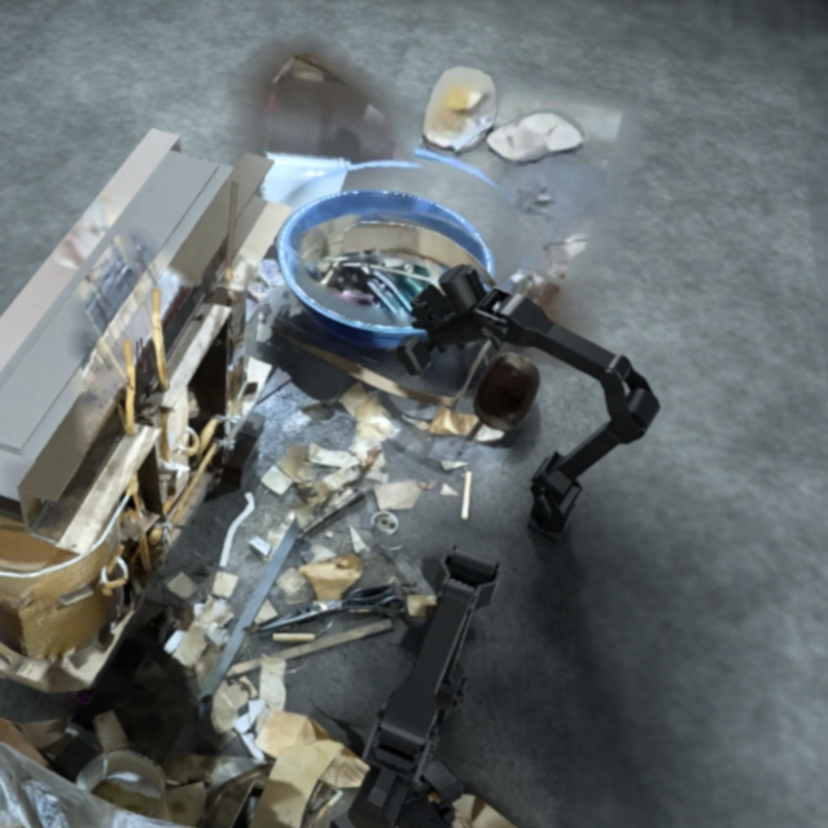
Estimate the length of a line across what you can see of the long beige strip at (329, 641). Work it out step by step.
Physical size ≈ 29.1 cm
Edge pixels: (228, 672), (391, 623)
Size in the image = sqrt((391 - 228)^2 + (672 - 623)^2) = 170 px
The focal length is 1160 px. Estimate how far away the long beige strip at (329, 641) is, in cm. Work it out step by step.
Distance = focal length * physical size / size in the image = 1160 * 29.1 / 170 = 198.6 cm
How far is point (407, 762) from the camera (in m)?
1.460
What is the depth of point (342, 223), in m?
2.628
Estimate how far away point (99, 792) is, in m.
1.730
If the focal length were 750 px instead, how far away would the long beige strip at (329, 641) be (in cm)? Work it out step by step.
Distance = focal length * physical size / size in the image = 750 * 29.1 / 170 = 128.4 cm
